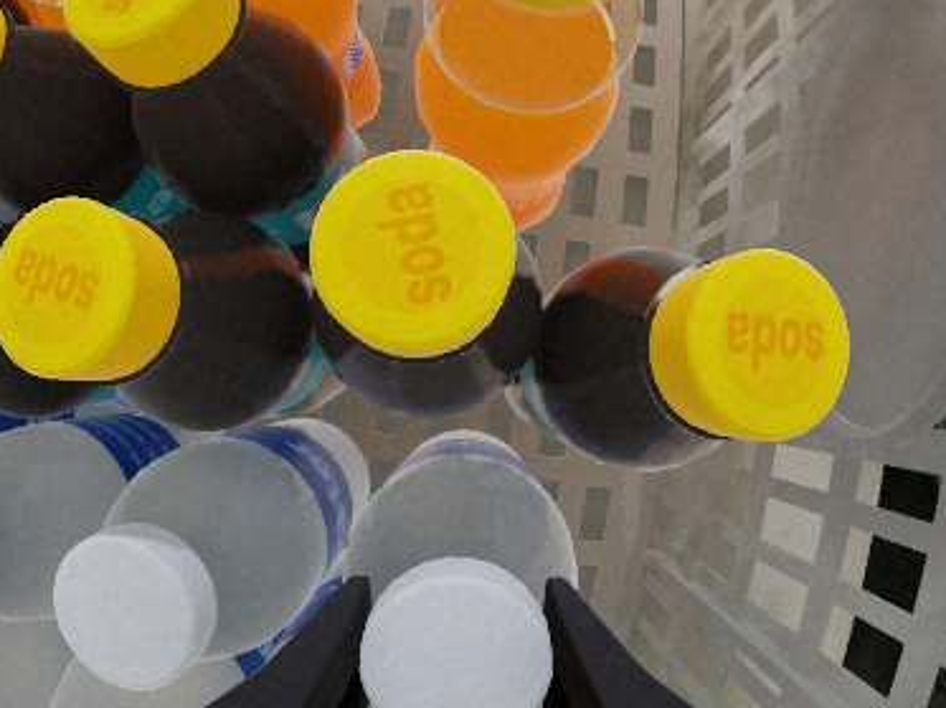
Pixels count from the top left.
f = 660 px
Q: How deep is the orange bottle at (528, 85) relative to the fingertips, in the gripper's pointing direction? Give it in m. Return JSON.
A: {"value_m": 0.057}
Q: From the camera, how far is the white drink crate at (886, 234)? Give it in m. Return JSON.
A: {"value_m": 0.118}
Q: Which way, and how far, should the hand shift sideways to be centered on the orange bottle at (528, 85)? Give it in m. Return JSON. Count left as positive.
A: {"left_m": -0.013}
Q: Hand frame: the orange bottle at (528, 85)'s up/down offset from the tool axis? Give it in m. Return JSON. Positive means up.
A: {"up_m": 0.080}
